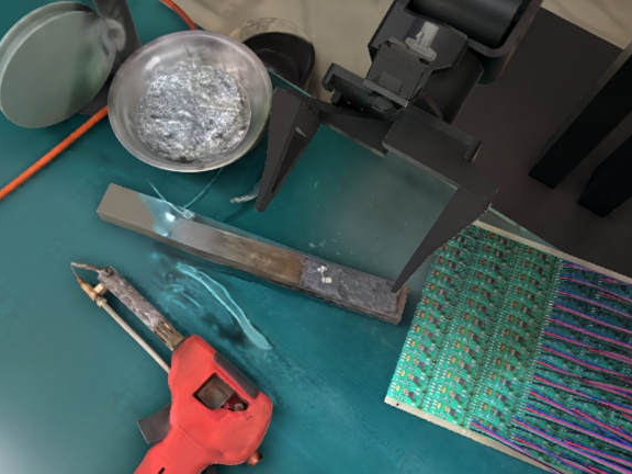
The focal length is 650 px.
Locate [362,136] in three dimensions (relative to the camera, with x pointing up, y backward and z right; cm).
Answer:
(6.7, -43.0, 3.1)

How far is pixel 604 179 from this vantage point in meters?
1.041

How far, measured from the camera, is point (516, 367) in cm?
49.8

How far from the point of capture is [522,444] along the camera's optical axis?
47.7cm

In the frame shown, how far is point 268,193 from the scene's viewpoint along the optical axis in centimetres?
41.8

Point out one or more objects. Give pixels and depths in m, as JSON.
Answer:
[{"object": "ribbon wire", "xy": [519, 450], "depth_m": 0.473}, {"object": "green circuit board", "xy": [579, 402], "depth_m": 0.493}, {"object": "grey-green round disc", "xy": [55, 71], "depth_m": 0.488}, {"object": "long rectangular bar", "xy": [221, 235], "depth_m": 0.501}, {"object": "silvery scraps", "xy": [218, 116], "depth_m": 0.545}]

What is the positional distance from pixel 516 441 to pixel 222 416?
0.703ft

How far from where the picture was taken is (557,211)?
112.1 centimetres

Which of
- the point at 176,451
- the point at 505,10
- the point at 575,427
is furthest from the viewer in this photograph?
the point at 575,427

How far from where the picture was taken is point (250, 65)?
1.783 ft

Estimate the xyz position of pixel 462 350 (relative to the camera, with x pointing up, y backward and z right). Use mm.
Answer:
(-87, -499, 112)

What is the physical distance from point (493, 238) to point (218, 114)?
0.820 ft

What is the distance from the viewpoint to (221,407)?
18.08 inches

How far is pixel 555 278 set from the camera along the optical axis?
0.525 m

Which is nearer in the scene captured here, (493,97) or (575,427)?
(575,427)

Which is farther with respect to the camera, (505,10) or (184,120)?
(184,120)

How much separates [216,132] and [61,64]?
0.431ft

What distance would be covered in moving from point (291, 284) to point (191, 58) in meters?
0.222
